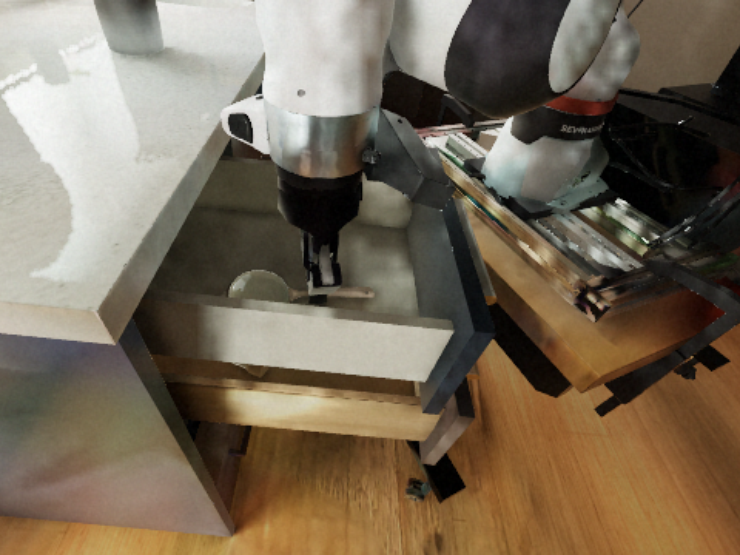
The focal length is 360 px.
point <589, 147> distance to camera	59.1 cm
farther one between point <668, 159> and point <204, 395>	Point <668, 159>
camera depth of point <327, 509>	94.0 cm
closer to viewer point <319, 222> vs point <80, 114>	Point <319, 222>
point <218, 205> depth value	52.9 cm
